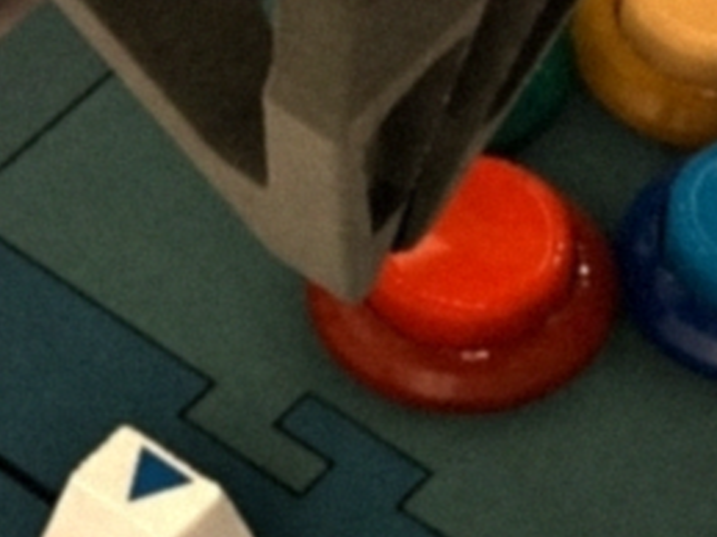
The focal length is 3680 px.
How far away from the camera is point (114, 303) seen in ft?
1.30

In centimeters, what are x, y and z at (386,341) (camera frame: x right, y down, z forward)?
(0.3, 0.8, 38.6)

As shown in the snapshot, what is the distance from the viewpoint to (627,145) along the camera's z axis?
1.346ft

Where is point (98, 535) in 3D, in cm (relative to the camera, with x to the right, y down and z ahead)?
(-2.6, 2.6, 36.3)

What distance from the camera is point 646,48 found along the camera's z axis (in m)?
0.41

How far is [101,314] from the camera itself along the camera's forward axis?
39.5 cm

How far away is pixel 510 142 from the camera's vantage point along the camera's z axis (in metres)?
0.41

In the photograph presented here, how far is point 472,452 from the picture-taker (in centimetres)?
38.4

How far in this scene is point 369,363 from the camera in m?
0.39

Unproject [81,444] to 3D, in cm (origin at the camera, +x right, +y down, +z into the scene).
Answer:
(-2.9, 1.8, 38.4)

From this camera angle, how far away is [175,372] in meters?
0.39

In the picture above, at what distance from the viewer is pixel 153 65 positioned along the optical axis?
0.33m
